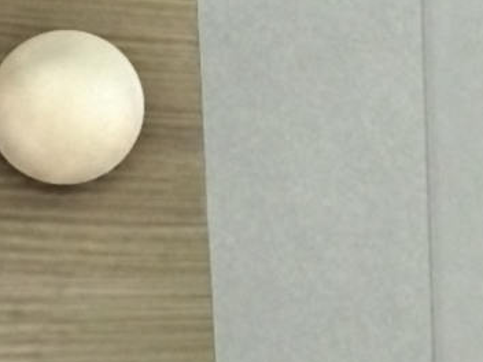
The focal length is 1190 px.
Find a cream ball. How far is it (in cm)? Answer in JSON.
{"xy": [36, 118], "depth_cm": 29.8}
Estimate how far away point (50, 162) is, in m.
0.30
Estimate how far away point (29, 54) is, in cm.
30.6
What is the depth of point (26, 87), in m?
0.30
